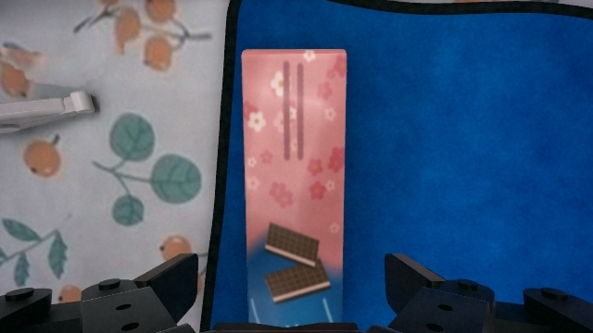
**Question:** What distance is there between the point at x=537, y=8 and the silver wire stand at x=44, y=107?
(A) 30.9 cm
(B) 20.8 cm
(C) 13.9 cm
**Answer:** A

**Question:** What's the distance to the silver wire stand at x=44, y=107 from the camera position?
(A) 15.3 cm
(B) 4.2 cm
(C) 29.0 cm
(D) 8.1 cm
**Answer:** A

**Question:** the depth at the point at x=295, y=305?
(A) 6.0 cm
(B) 12.6 cm
(C) 2.9 cm
**Answer:** B

**Question:** Depth order question: does the point at x=537, y=8 come after the point at x=316, y=229 going away from the camera?
(A) No
(B) Yes
**Answer:** B

